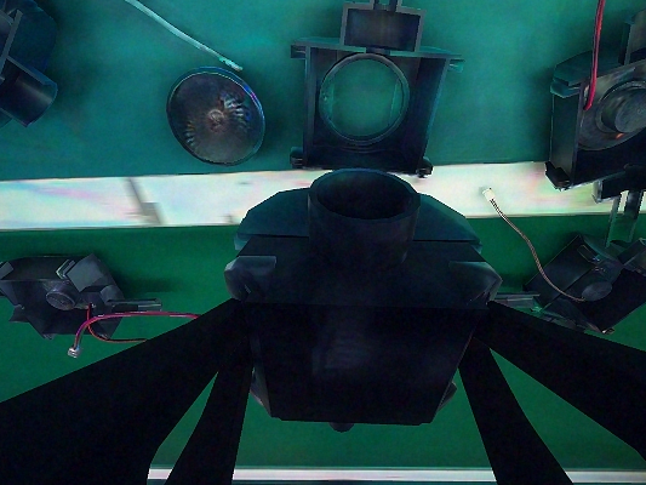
Input: Is it the white cord at (136, 4) or the open black housing at (45, 289) that's farther from the camera?
Output: open black housing
Input: From where the camera stands, is the dark round disc at (218, 132) or pixel (170, 460) closer?
Output: dark round disc at (218, 132)
Input: Tell me how far it is between the dark round disc at (218, 132) and the open black housing at (45, 289). Answer in centimeters.
Output: 20
Input: How far off is the dark housing at (604, 130) from whoever took this picture in centimeters?
Output: 17
Input: Pixel (541, 123) farther than pixel (216, 370) by in centimeters?
Output: 12
